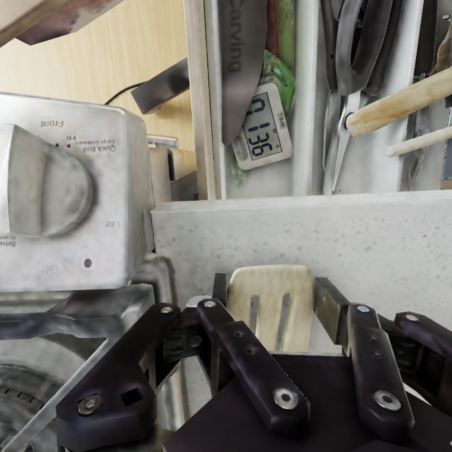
[INFO] the dark grey blade left-right offset from the fingertips: 0.6 cm to the left
[INFO] gripper line to the digital timer, vertical (wrist cam): 11.9 cm up
[INFO] the wooden utensil at pixel (363, 123) left-right offset from the fingertips: 10.6 cm to the right
[INFO] the wooden utensil at pixel (363, 123) up/down from approach axis (gripper frame): 11.6 cm up
[INFO] the kitchen shears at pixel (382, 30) offset left or right of the gripper: 11.8 cm to the right
[INFO] range to the green utensil at pixel (283, 21) from gripper tips: 27.2 cm
